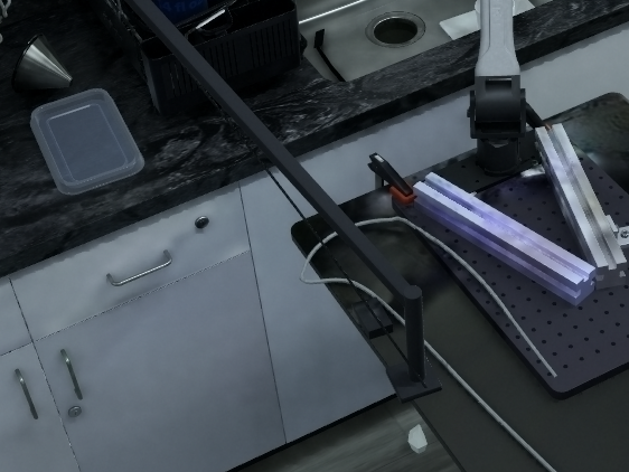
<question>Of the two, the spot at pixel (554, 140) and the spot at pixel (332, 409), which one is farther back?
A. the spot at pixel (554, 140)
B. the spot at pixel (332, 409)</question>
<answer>B</answer>
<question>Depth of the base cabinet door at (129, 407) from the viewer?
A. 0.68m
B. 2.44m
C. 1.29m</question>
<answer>B</answer>
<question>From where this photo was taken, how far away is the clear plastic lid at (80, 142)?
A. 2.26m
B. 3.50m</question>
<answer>A</answer>
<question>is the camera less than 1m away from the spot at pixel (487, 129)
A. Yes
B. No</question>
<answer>B</answer>
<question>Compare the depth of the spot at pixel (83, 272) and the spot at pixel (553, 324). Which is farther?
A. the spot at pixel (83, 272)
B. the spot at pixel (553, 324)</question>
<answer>A</answer>
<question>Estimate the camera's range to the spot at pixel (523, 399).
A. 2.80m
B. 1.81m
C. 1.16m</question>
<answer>B</answer>
